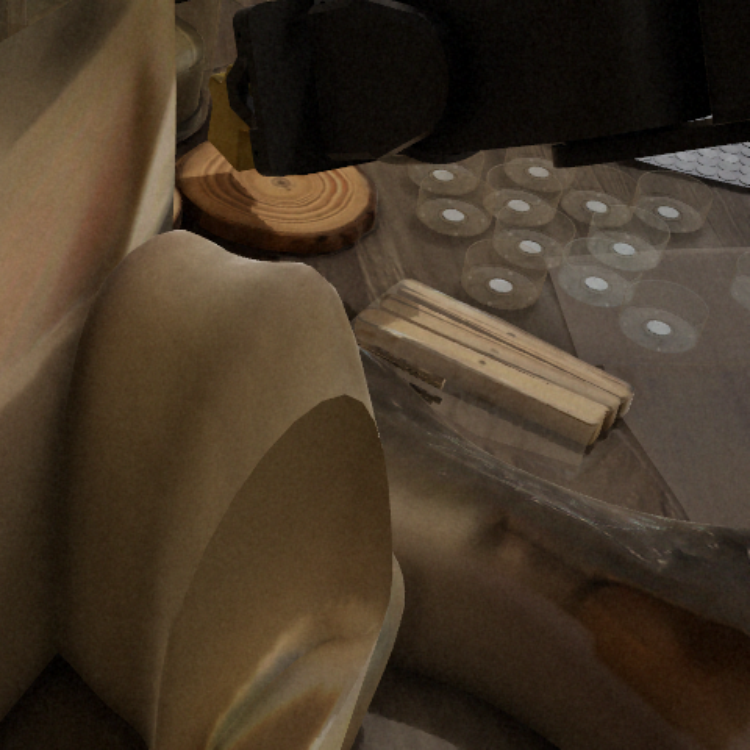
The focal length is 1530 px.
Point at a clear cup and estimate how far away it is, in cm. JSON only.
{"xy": [452, 199], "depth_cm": 74.7}
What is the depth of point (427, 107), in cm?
50.6
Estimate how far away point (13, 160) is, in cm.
36.2
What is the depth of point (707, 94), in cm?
46.6
